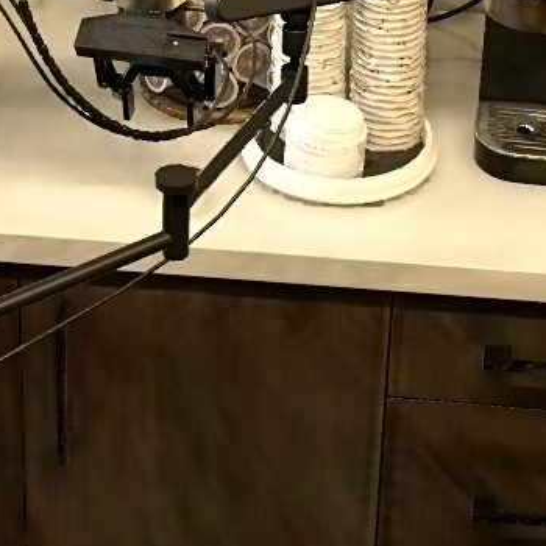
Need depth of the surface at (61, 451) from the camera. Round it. 3.1 m.
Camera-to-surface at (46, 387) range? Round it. 3.1 m.
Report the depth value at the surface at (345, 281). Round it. 3.0 m.
